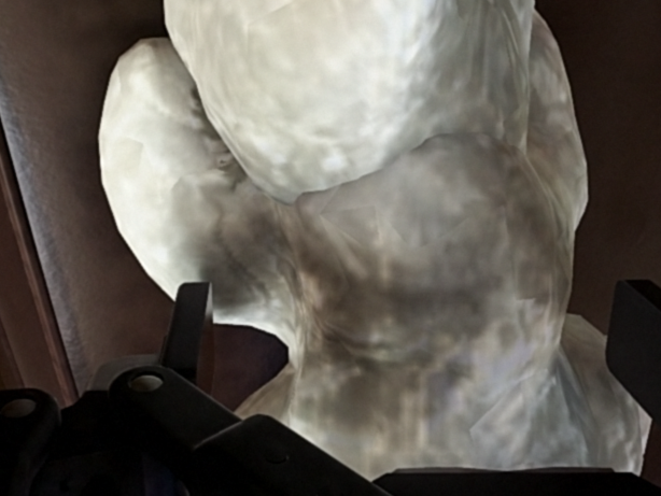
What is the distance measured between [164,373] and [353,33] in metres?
0.06

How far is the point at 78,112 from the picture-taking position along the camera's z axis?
0.579 feet

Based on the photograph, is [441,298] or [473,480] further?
[441,298]

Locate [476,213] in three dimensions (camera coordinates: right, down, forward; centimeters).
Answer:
(2.4, -0.6, 12.3)

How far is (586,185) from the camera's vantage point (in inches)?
7.35

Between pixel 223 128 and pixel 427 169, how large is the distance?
0.04m

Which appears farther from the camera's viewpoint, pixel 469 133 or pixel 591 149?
pixel 591 149

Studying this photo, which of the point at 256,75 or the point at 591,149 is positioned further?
the point at 591,149

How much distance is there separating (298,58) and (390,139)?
0.02 m

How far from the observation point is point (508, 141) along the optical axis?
138mm

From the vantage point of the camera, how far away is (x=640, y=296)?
15.4cm

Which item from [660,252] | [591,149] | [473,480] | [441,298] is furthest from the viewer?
[660,252]

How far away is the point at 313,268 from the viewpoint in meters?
0.14

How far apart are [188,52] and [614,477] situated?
104 millimetres

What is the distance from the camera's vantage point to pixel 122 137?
15.7 centimetres

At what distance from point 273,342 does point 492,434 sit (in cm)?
10.0

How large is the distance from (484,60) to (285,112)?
0.125 feet

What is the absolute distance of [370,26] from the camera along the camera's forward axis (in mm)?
109

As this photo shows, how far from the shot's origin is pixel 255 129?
12.4cm

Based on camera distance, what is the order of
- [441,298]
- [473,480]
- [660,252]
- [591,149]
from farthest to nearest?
1. [660,252]
2. [591,149]
3. [441,298]
4. [473,480]

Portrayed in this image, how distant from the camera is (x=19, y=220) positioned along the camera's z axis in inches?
7.17

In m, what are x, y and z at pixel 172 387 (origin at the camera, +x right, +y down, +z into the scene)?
(-0.024, 0.021, 0.111)

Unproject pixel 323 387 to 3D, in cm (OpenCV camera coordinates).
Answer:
(-0.2, 2.6, 13.9)
